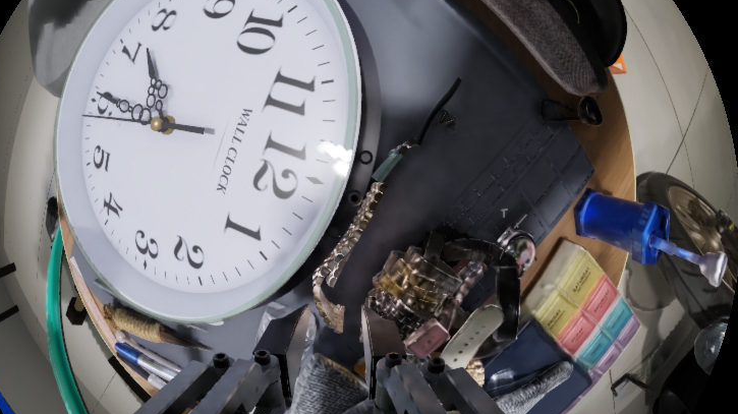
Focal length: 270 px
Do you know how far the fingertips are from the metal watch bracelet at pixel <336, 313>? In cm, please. approx. 1.3 cm
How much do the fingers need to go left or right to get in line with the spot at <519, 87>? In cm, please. right by 11.5 cm
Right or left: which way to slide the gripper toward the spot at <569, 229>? right
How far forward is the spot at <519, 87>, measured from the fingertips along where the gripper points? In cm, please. approx. 0.5 cm
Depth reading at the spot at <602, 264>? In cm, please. approx. 15.5 cm
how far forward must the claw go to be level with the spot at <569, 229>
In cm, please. approx. 1.4 cm
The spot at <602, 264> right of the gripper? yes
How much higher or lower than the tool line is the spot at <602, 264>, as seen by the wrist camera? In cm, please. up by 1.0 cm
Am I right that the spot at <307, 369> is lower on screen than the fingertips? yes
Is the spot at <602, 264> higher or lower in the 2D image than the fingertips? higher
